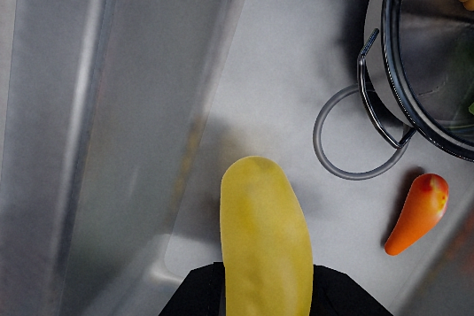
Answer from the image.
[request] how long is the small carrot actually, not in the image
No need to be exact.
[reply] Around 4 centimetres.
[request] distance from camera to the small carrot? No need to be exact.
[reply] Around 11 centimetres.
